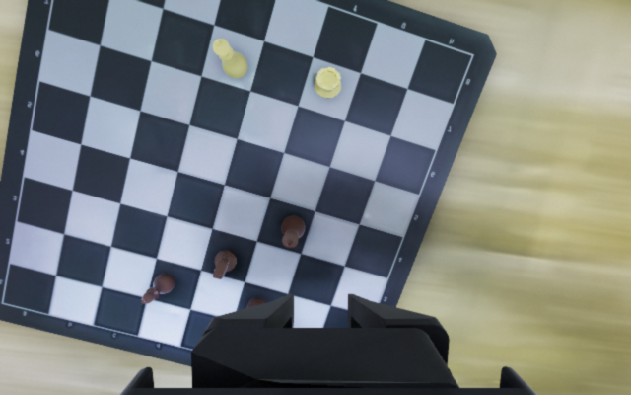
<question>I'm trying to aim at pixel (264, 82) — tell me the sideways and up/down shift.</question>
<answer>Needs 0.041 m left and 0.138 m up to point at pixel (264, 82).</answer>
<question>I'm trying to aim at pixel (210, 71) — tell me the sideways and up/down shift.</question>
<answer>Needs 0.080 m left and 0.146 m up to point at pixel (210, 71).</answer>
<question>I'm trying to aim at pixel (175, 209) — tell me the sideways and up/down shift.</question>
<answer>Needs 0.113 m left and 0.043 m up to point at pixel (175, 209).</answer>
<question>Would the hand remain short of pixel (175, 209) following a 0.04 m forward move along its axis?</question>
<answer>Yes.</answer>
<question>I need the approach-axis distance from the fingertips to pixel (210, 71).</question>
<answer>Still 0.066 m.</answer>
<question>Could you estimate how far pixel (264, 82) is from the camera?</question>
<answer>0.212 m, roughly.</answer>
